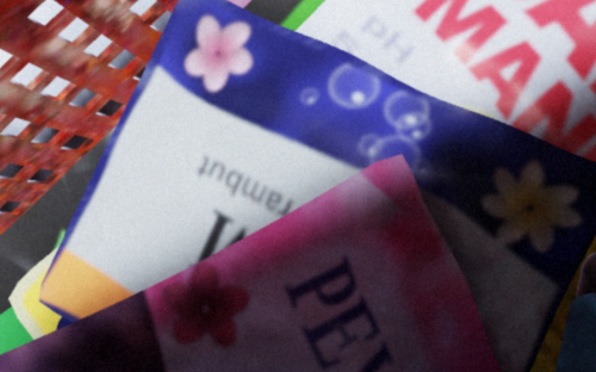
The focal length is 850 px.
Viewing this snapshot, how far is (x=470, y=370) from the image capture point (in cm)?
13.3

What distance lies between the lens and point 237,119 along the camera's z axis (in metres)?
0.15

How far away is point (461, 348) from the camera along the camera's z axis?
0.13m

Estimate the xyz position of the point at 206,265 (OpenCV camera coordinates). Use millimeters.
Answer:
(-15, 13, 144)

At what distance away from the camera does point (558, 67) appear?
13.9 cm

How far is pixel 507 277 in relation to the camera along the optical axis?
0.14m

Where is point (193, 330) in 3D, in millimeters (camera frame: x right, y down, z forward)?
(-18, 24, 143)

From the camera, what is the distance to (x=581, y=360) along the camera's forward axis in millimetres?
107

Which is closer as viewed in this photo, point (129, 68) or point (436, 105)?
point (436, 105)

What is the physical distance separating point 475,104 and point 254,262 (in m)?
0.05

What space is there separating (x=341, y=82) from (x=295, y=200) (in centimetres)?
2.2

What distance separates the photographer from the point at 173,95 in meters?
0.15

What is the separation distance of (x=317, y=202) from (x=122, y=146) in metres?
0.04

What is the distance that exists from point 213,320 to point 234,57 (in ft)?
0.15

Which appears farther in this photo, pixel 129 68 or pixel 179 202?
pixel 129 68

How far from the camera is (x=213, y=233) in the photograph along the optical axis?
14.5 cm

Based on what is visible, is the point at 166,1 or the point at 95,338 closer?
the point at 95,338

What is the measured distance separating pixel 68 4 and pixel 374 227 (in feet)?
0.26

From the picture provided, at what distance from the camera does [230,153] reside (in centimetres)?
14.6

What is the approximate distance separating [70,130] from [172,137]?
0.07m

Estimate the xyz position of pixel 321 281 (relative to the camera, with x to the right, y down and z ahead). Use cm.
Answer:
(0.4, 1.6, 13.9)
